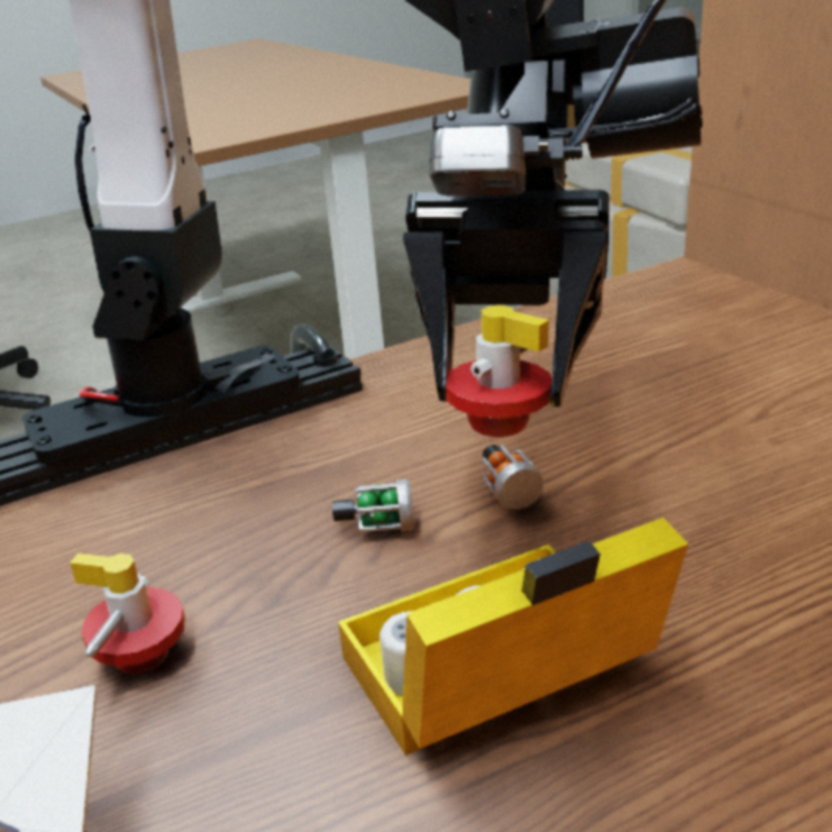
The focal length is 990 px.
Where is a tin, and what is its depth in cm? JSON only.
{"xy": [554, 650], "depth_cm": 41.9}
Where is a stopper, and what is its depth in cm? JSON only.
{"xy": [511, 395], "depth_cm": 46.7}
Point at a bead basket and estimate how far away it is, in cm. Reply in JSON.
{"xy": [515, 478], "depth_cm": 59.2}
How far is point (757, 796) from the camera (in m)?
0.40
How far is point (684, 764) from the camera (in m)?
0.42
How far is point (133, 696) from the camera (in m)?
0.50
